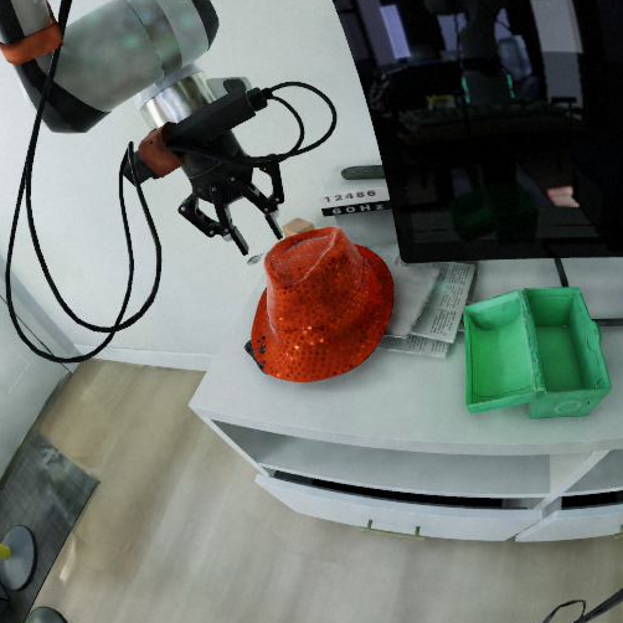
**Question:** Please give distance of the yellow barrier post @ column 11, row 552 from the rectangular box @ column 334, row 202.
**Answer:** 1.806 meters

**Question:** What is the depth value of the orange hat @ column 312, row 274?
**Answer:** 0.378 meters

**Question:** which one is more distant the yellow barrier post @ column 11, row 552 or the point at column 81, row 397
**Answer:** the point at column 81, row 397

